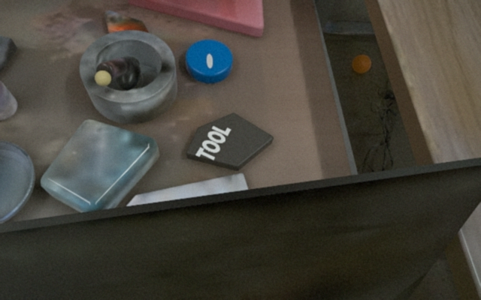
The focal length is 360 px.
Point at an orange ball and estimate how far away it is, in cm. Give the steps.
Pixel: (361, 61)
Edges: (361, 54), (361, 73)
Apparent size = 73 - 54 = 19 px
True size ≈ 7.5 cm
Distance from the camera = focal length · true size / apparent size = 360 · 7.5 / 19 = 142.1 cm
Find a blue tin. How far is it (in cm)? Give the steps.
Pixel: (216, 57)
Edges: (185, 61), (232, 61)
Apparent size = 232 - 185 = 47 px
True size ≈ 6.0 cm
Distance from the camera = focal length · true size / apparent size = 360 · 6.0 / 47 = 46.0 cm
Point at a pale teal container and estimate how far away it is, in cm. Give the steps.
Pixel: (86, 181)
Edges: (70, 206), (127, 130)
Apparent size = √((127 - 70)² + (206 - 130)²) = 95 px
True size ≈ 9.6 cm
Distance from the camera = focal length · true size / apparent size = 360 · 9.6 / 95 = 36.4 cm
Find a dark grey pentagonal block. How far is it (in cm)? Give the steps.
Pixel: (219, 148)
Edges: (197, 127), (251, 159)
Apparent size = √((251 - 197)² + (159 - 127)²) = 63 px
True size ≈ 7.5 cm
Distance from the camera = focal length · true size / apparent size = 360 · 7.5 / 63 = 42.9 cm
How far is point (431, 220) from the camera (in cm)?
25.3
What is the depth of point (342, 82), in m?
1.499
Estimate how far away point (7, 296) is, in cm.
22.2
